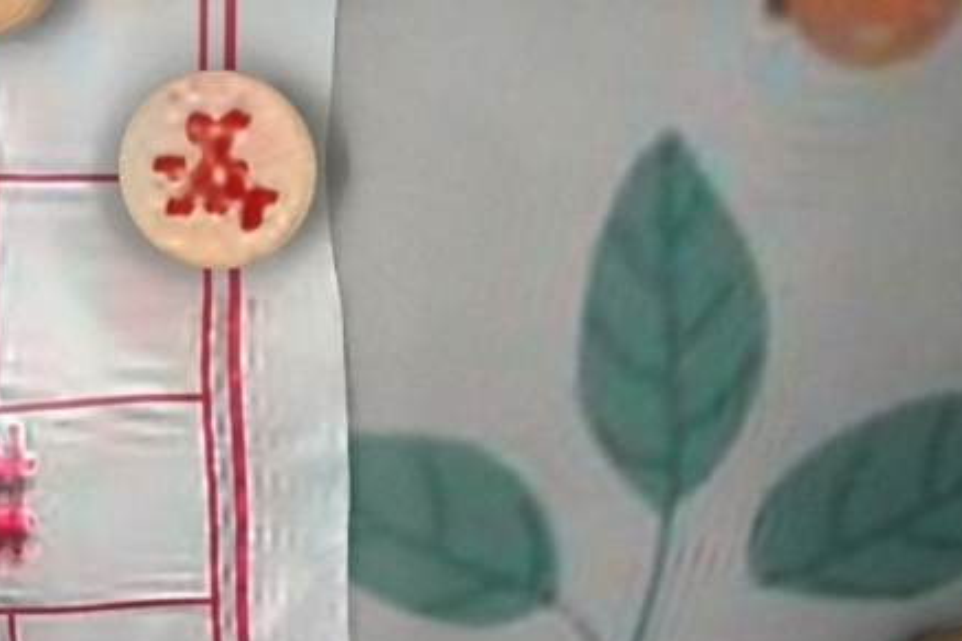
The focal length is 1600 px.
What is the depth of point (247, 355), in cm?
21.4
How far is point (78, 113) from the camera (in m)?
0.209
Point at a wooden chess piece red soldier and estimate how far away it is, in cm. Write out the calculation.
Pixel: (223, 164)
Edges: (118, 169), (316, 169)
Size in the image = 316 − 118 = 198 px
Physical size ≈ 2.5 cm
Depth = focal length × physical size ÷ size in the image = 1600 × 2.5 ÷ 198 = 20.2 cm
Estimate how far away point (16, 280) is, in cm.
21.2
